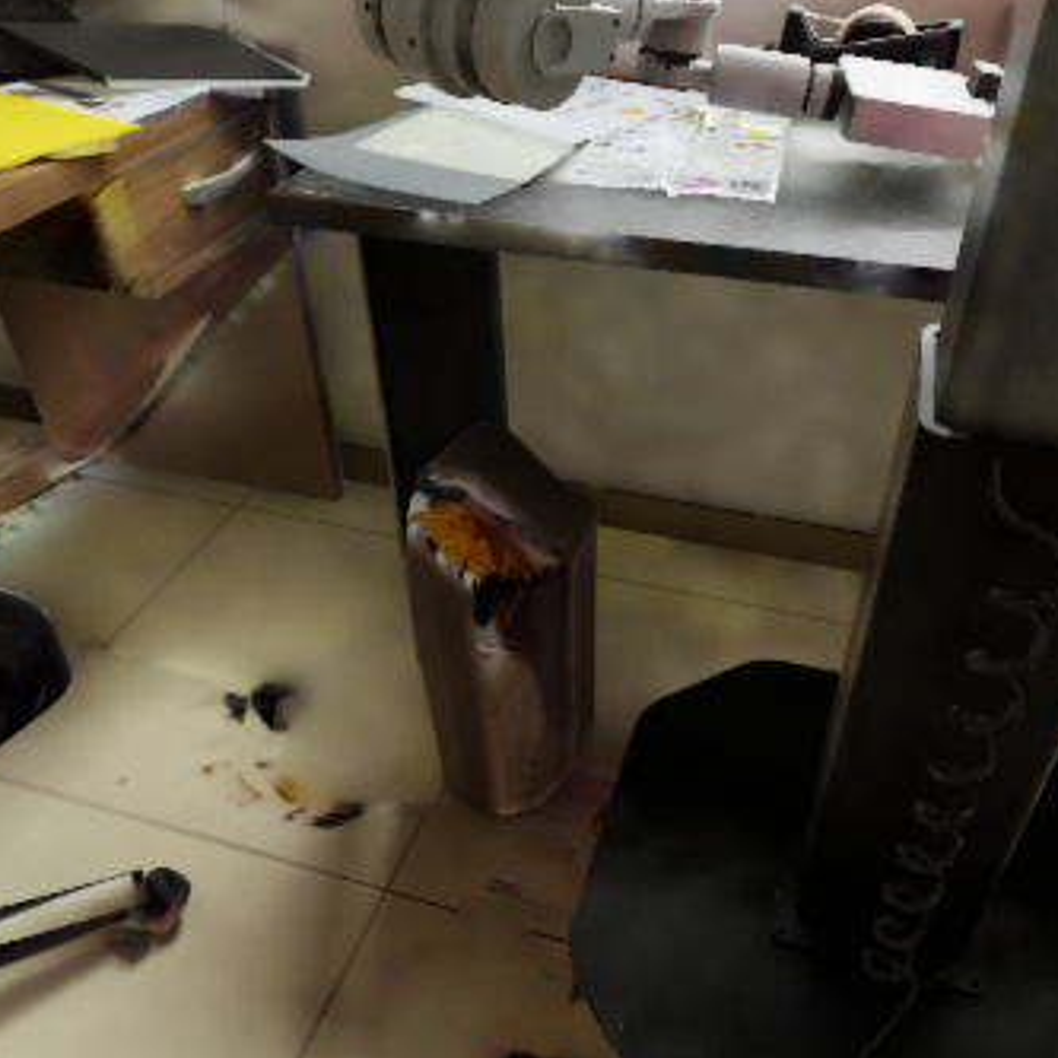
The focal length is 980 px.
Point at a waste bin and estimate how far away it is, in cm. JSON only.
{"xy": [497, 500], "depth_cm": 109.1}
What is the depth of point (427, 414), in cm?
130.7
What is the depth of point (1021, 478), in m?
0.54
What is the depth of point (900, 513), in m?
0.58
